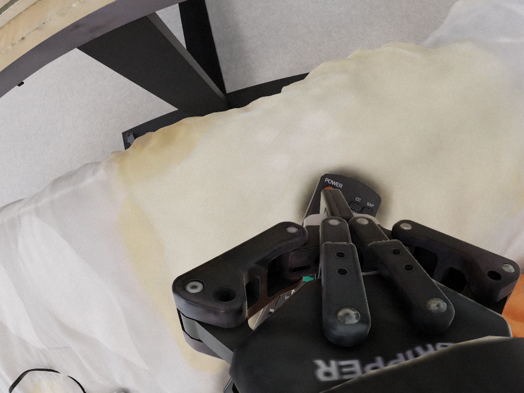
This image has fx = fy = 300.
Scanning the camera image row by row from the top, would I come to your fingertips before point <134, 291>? yes
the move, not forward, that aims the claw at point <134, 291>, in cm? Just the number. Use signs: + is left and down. [+15.3, +9.6]
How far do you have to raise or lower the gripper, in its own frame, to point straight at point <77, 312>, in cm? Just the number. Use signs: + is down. +12.8
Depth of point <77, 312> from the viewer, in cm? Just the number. 21.3
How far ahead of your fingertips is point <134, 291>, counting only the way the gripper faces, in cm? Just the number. 2.2
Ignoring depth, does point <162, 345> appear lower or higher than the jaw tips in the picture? lower
